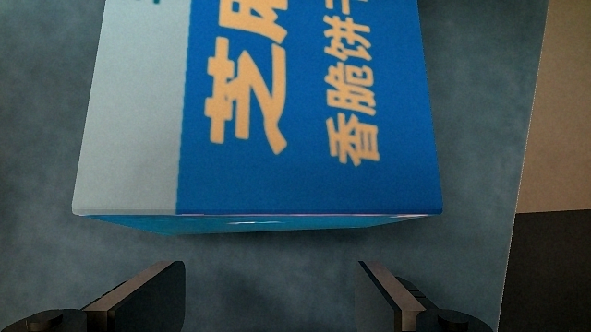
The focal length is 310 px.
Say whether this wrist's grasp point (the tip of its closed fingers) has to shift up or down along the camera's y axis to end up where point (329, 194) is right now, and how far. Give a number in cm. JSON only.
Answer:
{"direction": "up", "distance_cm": 3.3}

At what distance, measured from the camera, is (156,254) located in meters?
0.12

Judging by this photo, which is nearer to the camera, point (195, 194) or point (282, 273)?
point (195, 194)

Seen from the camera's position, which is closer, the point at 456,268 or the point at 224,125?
the point at 224,125

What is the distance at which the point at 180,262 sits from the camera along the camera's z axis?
0.309ft

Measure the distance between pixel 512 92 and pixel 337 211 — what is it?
0.377 feet

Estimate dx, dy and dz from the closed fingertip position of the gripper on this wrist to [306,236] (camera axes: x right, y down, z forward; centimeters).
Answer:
(1.2, -1.1, 3.0)

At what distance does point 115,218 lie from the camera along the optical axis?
3.33 inches

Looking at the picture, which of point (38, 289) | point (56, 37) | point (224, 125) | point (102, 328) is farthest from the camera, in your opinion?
point (56, 37)

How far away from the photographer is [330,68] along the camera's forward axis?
87mm

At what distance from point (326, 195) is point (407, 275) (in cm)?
6.8

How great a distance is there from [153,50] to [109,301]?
0.217 ft

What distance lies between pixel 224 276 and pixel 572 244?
10.51 inches

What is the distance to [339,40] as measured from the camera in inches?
3.50

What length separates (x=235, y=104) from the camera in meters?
0.08

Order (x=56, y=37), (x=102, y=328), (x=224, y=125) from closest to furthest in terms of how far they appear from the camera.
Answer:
1. (x=102, y=328)
2. (x=224, y=125)
3. (x=56, y=37)

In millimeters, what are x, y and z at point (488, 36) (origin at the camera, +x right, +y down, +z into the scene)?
(90, -61, 144)

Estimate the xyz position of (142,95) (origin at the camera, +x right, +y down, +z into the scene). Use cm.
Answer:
(-4.2, -2.0, 8.4)

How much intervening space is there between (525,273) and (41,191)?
13.90 inches

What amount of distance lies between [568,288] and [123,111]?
30.9 centimetres

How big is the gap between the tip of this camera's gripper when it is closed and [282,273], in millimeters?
28

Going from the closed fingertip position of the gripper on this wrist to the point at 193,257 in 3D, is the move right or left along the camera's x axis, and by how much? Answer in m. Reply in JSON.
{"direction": "left", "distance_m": 0.033}

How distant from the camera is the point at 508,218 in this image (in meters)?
0.13

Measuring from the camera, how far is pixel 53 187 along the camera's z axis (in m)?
0.13

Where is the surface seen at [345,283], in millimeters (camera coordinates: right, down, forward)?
(20, 47, 122)

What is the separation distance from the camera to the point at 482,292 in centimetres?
12.1
